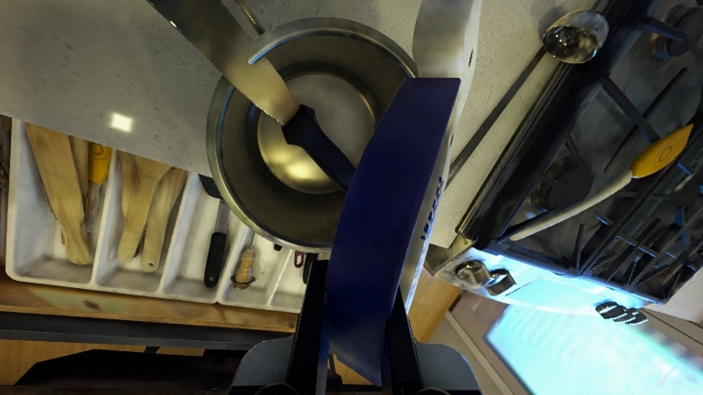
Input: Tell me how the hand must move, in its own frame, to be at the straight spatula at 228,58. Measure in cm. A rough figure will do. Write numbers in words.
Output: Seven centimetres to the left, then eight centimetres up, then nine centimetres forward
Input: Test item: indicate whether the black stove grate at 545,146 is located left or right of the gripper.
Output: Right
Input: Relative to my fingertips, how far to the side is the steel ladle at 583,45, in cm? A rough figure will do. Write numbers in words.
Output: Twenty-eight centimetres to the right
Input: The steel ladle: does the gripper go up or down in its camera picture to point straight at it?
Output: Up
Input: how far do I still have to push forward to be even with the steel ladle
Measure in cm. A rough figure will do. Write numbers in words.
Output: Twenty-seven centimetres
